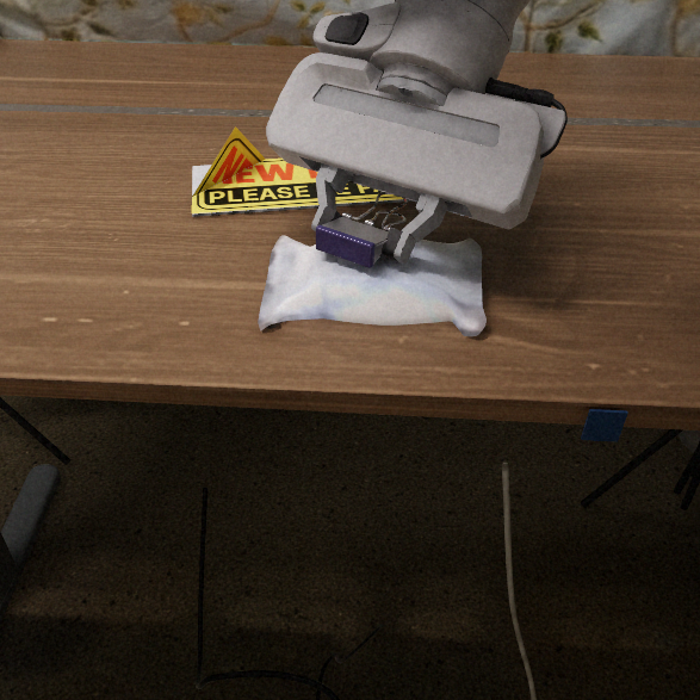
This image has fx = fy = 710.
<question>Check whether the distance from the camera to the bumper sticker at <256, 186> exceeds 100cm.
(a) No
(b) Yes</question>
<answer>a</answer>
<question>How far from the camera would you say the white package at <333, 289> is?
(a) 32.1cm
(b) 48.7cm</question>
<answer>b</answer>
<question>So how far away from us is the binder clip at <335, 237> in this picture?
(a) 97.0cm
(b) 47.9cm
(c) 397.6cm
(d) 196.4cm</question>
<answer>b</answer>
